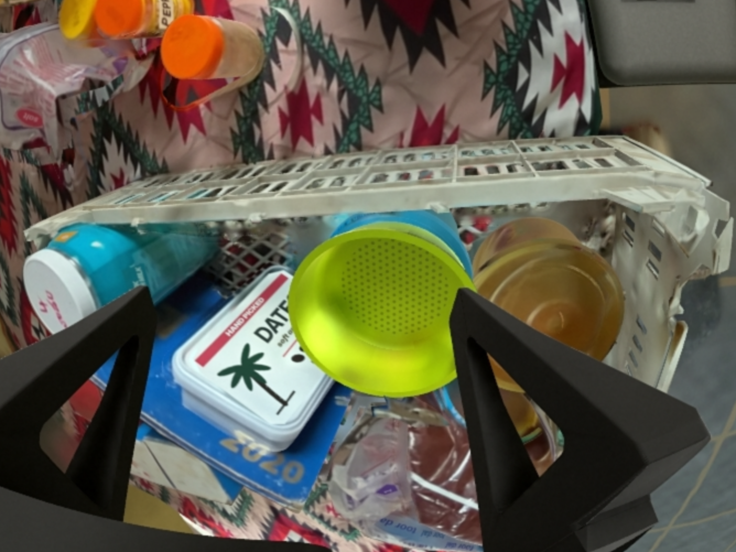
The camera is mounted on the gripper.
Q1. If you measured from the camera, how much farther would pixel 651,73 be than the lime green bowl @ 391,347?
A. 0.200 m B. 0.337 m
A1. A

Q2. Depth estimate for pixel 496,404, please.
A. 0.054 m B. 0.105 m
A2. B

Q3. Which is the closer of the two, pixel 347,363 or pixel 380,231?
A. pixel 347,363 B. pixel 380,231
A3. B

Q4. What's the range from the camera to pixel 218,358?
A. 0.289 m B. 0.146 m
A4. A

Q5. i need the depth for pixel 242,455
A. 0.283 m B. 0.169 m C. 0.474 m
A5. A

